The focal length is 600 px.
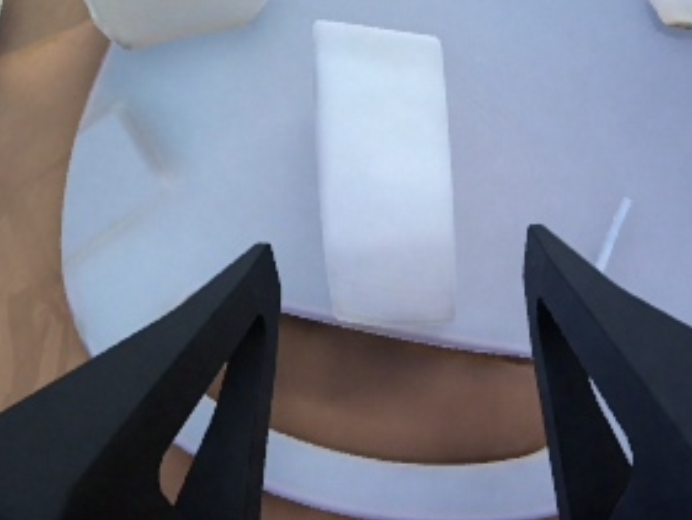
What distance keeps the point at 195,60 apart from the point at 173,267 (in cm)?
6.4

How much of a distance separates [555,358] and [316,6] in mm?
128

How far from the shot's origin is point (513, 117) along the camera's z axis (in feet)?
0.507

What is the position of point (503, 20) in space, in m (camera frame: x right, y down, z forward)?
(0.046, -0.071, 0.162)

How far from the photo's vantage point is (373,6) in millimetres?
169

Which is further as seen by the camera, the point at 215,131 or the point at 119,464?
the point at 215,131

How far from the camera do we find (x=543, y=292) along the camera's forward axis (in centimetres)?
9.9

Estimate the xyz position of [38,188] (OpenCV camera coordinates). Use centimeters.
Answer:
(-10.0, -1.8, 17.6)

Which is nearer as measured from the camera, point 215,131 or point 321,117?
point 321,117

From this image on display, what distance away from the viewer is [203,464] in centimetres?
10.4

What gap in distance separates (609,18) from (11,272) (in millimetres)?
204

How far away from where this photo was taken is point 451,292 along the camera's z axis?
0.340 feet

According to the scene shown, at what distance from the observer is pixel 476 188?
151 millimetres

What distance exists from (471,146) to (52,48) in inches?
6.00

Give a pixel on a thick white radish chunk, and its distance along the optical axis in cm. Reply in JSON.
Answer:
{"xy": [392, 156], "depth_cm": 9.8}

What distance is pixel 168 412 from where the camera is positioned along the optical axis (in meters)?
0.074

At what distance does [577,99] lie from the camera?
0.153 meters
